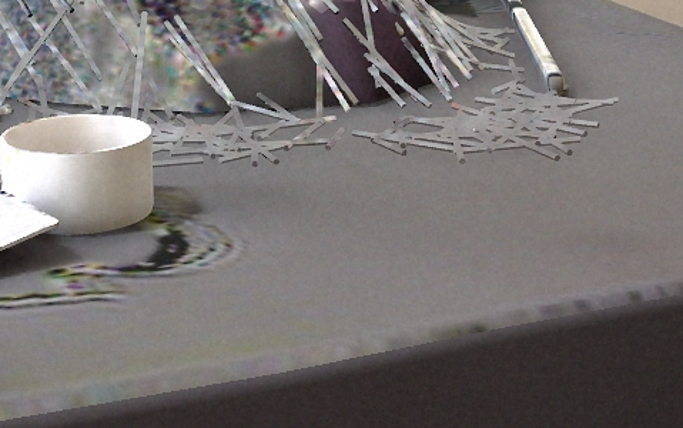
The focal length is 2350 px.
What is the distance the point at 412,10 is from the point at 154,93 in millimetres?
83

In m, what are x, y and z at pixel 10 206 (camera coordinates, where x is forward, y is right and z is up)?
(0.571, -0.081, 0.002)

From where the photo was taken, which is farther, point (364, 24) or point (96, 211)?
point (364, 24)

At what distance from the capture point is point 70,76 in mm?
690

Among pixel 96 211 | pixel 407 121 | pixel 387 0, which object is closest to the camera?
pixel 96 211

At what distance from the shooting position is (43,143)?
0.603 metres

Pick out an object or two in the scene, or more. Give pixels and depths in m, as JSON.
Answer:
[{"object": "white cap", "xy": [113, 183], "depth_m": 0.574}]

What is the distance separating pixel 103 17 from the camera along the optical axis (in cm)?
69.4

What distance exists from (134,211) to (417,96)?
4.83 inches

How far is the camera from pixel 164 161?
62.5cm

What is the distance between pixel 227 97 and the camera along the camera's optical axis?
675 mm

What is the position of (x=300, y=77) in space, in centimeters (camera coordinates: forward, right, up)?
(68.2, -1.2, 4.0)

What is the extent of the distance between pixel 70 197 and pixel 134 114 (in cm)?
9.2

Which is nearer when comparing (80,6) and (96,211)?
(96,211)

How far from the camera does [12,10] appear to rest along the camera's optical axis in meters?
0.704

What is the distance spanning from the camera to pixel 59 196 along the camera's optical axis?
1.874 feet

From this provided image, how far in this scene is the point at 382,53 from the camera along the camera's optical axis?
69.2 centimetres
